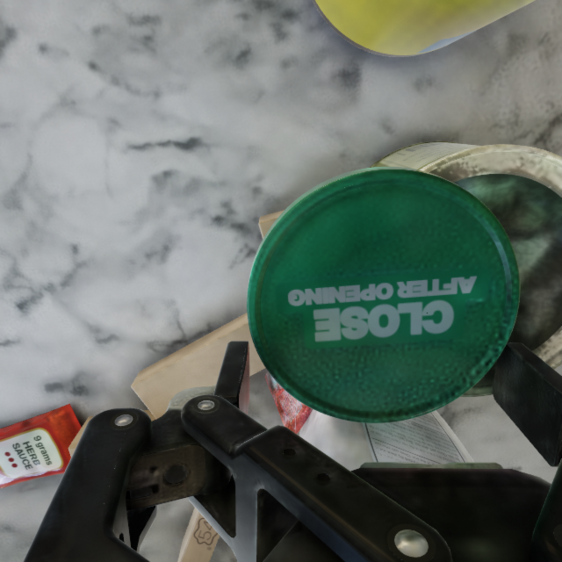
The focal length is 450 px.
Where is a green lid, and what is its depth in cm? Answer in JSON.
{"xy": [383, 336], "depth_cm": 14.7}
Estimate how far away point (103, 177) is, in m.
0.196
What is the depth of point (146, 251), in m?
0.207
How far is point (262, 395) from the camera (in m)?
0.231
